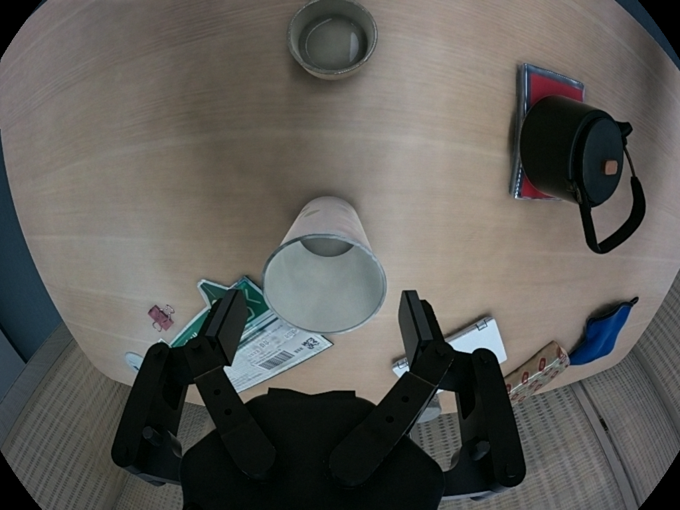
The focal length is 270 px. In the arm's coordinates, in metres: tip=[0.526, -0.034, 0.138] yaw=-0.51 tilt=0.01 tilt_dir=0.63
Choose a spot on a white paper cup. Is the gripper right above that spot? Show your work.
White paper cup: at (304, 271)
Going straight down, the gripper lands at: (327, 227)
Gap right in the picture ~ -0.018 m
Gap up in the picture ~ -0.026 m
Picture right, in the arm's axes = (cos(yaw), sin(yaw)) = (cos(-0.51), sin(-0.51)) = (0.873, -0.488)
Picture up, in the arm's axes = (-sin(yaw), cos(yaw)) = (0.488, 0.873)
Move = gap right * picture right + gap up * picture up = -0.018 * (0.873, -0.488) + (-0.026) * (0.488, 0.873) = (-0.028, -0.014) m
Target = tip + move = (0.526, -0.034) + (-0.028, -0.014) = (0.498, -0.048) m
Length of the move = sqrt((-0.028)**2 + (-0.014)**2) = 0.031 m
Lined up (within 0.02 m)? 0.031 >= 0.02, so no
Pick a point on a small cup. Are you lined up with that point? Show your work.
Small cup: at (337, 36)
Going straight down, the gripper lands at: (327, 227)
Gap right in the picture ~ 0.008 m
Gap up in the picture ~ 0.153 m
Picture right, in the arm's axes = (cos(yaw), sin(yaw)) = (cos(-0.51), sin(-0.51)) = (0.873, -0.488)
Picture up, in the arm's axes = (-sin(yaw), cos(yaw)) = (0.488, 0.873)
Move = gap right * picture right + gap up * picture up = 0.008 * (0.873, -0.488) + 0.153 * (0.488, 0.873) = (0.082, 0.130) m
Target = tip + move = (0.526, -0.034) + (0.082, 0.130) = (0.608, 0.096) m
Length of the move = sqrt(0.082**2 + 0.130**2) = 0.154 m
Lined up (within 0.02 m)? 0.154 >= 0.02, so no
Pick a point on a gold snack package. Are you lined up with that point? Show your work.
Gold snack package: at (525, 374)
Going straight down, the gripper lands at: (327, 227)
Gap right in the picture ~ 0.317 m
Gap up in the picture ~ -0.250 m
Picture right, in the arm's axes = (cos(yaw), sin(yaw)) = (cos(-0.51), sin(-0.51)) = (0.873, -0.488)
Picture up, in the arm's axes = (-sin(yaw), cos(yaw)) = (0.488, 0.873)
Move = gap right * picture right + gap up * picture up = 0.317 * (0.873, -0.488) + (-0.250) * (0.488, 0.873) = (0.155, -0.373) m
Target = tip + move = (0.526, -0.034) + (0.155, -0.373) = (0.681, -0.407) m
Length of the move = sqrt(0.155**2 + (-0.373)**2) = 0.404 m
Lined up (within 0.02 m)? 0.404 >= 0.02, so no
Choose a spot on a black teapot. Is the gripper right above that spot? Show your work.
Black teapot: at (541, 155)
Going straight down, the gripper lands at: (327, 227)
Gap right in the picture ~ 0.163 m
Gap up in the picture ~ 0.081 m
Picture right, in the arm's axes = (cos(yaw), sin(yaw)) = (cos(-0.51), sin(-0.51)) = (0.873, -0.488)
Picture up, in the arm's axes = (-sin(yaw), cos(yaw)) = (0.488, 0.873)
Move = gap right * picture right + gap up * picture up = 0.163 * (0.873, -0.488) + 0.081 * (0.488, 0.873) = (0.182, -0.009) m
Target = tip + move = (0.526, -0.034) + (0.182, -0.009) = (0.708, -0.043) m
Length of the move = sqrt(0.182**2 + (-0.009)**2) = 0.182 m
Lined up (within 0.02 m)? 0.182 >= 0.02, so no
